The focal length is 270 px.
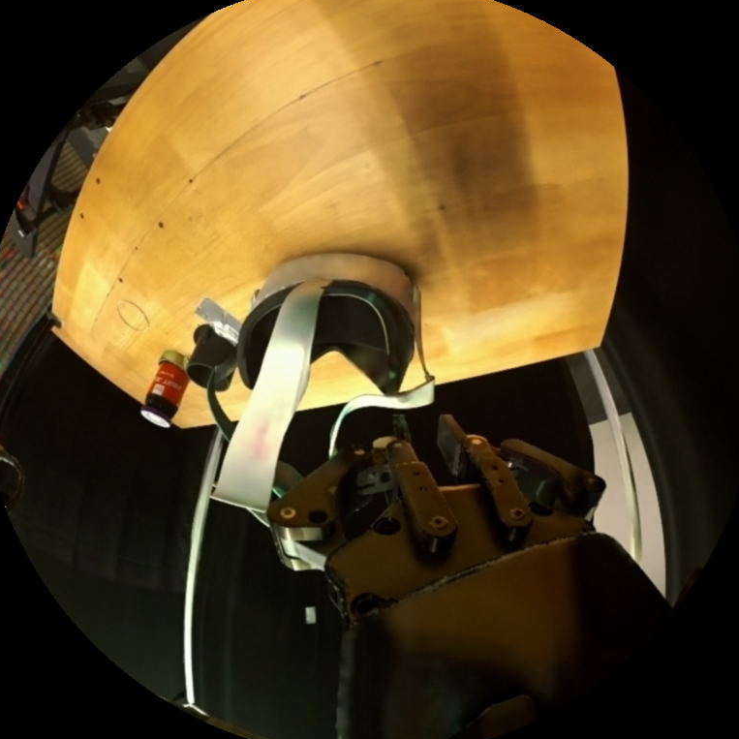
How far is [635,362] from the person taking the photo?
1.011ft

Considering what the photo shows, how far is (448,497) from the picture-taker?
0.09m

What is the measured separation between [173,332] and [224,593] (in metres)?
0.89

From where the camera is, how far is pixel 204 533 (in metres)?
0.76

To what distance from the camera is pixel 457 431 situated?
0.460 feet

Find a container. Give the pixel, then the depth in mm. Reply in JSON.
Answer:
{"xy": [172, 394], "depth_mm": 396}

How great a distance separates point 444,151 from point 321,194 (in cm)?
12.1

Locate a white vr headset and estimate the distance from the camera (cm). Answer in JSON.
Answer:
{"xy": [383, 307], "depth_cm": 19.6}

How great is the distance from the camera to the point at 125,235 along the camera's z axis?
0.731ft

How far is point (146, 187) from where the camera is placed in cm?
17.9

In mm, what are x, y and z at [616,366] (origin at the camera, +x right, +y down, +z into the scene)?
(548, -6, 417)

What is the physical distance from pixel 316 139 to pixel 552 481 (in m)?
0.29

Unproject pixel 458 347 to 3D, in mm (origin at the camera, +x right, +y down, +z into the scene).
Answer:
(131, -33, 380)

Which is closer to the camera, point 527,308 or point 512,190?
point 512,190

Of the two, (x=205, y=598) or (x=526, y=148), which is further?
(x=205, y=598)

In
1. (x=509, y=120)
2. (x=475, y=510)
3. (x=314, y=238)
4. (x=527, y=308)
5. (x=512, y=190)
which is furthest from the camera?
(x=527, y=308)

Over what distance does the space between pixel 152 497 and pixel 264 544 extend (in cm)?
42.9

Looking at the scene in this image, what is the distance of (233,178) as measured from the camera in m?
0.19

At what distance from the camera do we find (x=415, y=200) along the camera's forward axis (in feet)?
0.71
